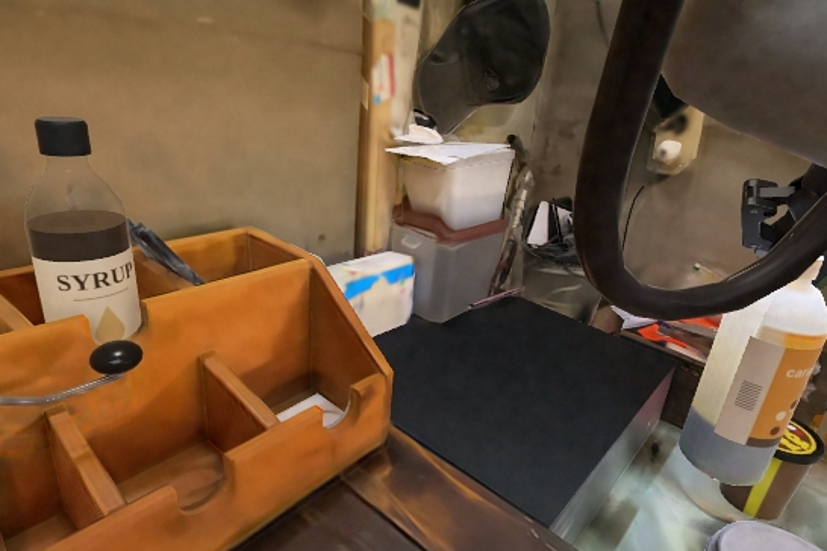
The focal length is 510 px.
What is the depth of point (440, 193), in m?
0.678
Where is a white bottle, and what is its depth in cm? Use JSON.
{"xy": [717, 424], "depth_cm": 48.1}
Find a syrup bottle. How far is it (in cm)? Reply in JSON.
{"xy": [70, 205], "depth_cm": 34.1}
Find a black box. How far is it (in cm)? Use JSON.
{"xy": [582, 397], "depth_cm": 63.8}
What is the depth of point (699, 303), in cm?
31.2
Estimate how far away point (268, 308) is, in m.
0.476
